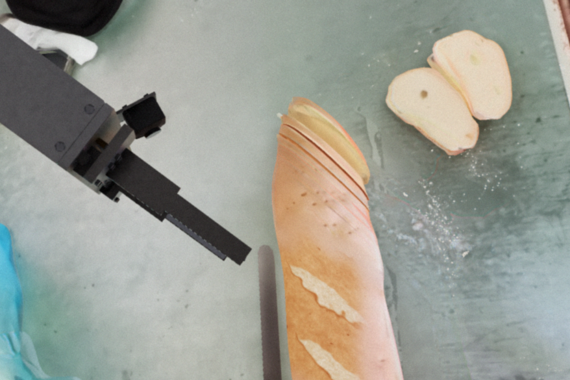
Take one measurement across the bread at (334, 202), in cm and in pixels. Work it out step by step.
Real size ≈ 14.4 cm
Edges: (277, 155), (376, 237)
Apparent size = √((376 − 277)² + (237 − 155)²) = 129 px
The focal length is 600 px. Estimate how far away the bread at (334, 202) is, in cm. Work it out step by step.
Depth = focal length × real size / apparent size = 600 × 14.4 / 129 = 67.0 cm
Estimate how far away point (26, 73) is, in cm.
32.2
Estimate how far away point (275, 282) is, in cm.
67.5
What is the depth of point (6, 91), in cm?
32.1
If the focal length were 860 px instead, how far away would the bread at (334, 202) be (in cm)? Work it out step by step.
Depth = focal length × real size / apparent size = 860 × 14.4 / 129 = 96.0 cm
